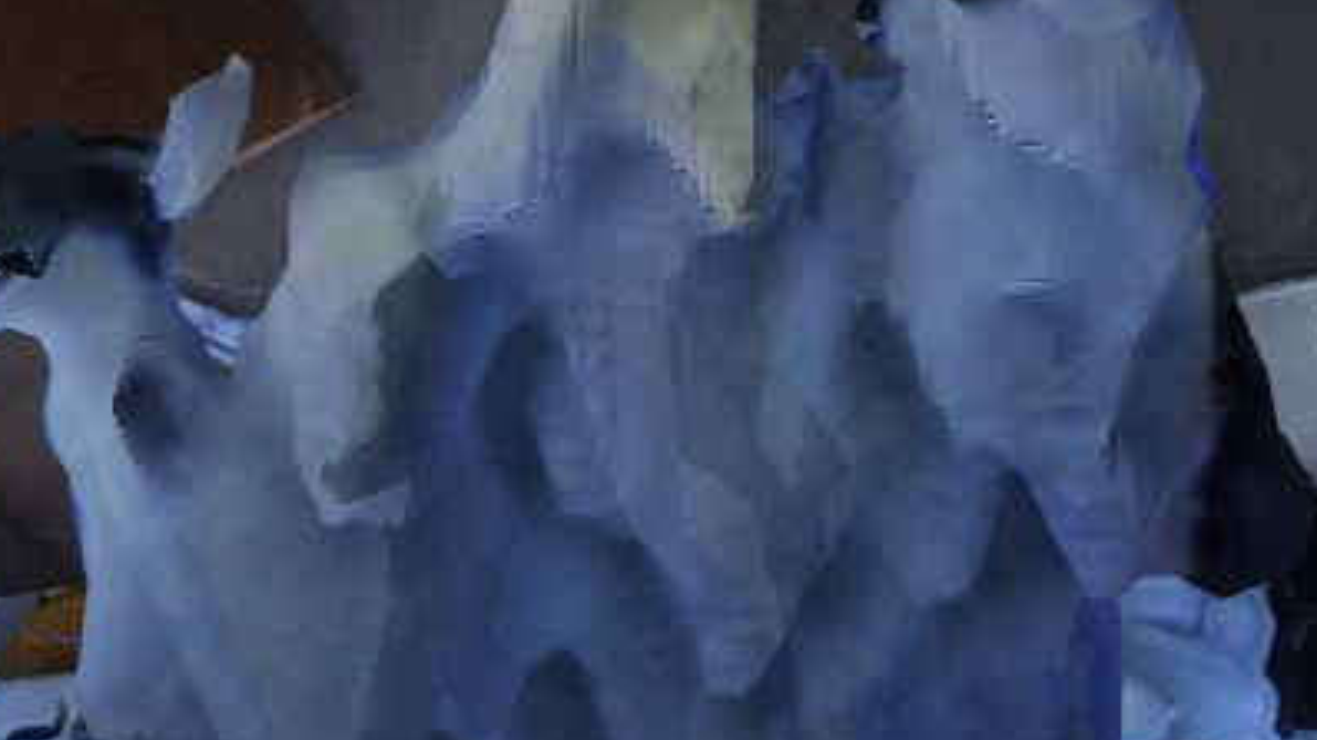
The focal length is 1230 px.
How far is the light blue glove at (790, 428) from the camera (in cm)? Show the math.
Real span ≈ 13.0 cm
Opposite edges: (73, 686), (1223, 273)
Span in pixels = √((1223 − 73)² + (686 − 273)²) = 1222 px
Depth = focal length × real span ÷ span in pixels = 1230 × 13.0 ÷ 1222 = 13.1 cm
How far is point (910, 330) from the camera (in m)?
0.128
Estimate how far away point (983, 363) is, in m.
0.119
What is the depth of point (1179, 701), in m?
0.595
